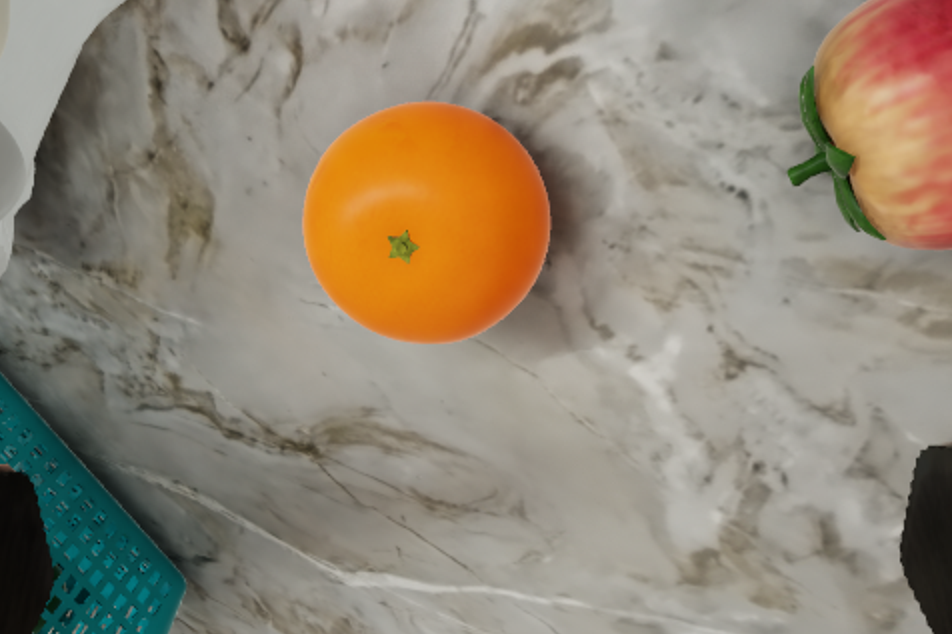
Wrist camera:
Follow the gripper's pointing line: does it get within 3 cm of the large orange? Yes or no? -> Yes.
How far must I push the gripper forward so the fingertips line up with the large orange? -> 14.9 cm.
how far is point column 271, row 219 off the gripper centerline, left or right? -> Left by 8.0 cm.
